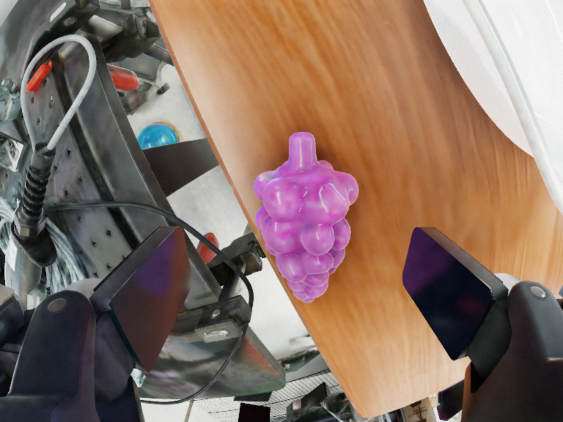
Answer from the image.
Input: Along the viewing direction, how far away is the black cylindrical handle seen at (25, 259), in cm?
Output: 12.4 cm
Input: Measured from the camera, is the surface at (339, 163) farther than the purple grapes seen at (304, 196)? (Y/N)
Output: Y
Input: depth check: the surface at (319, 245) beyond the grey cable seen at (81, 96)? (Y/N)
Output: N
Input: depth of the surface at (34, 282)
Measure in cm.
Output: 14.5 cm
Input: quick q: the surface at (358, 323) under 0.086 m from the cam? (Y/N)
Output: N
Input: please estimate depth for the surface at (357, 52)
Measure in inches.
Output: 3.8 in
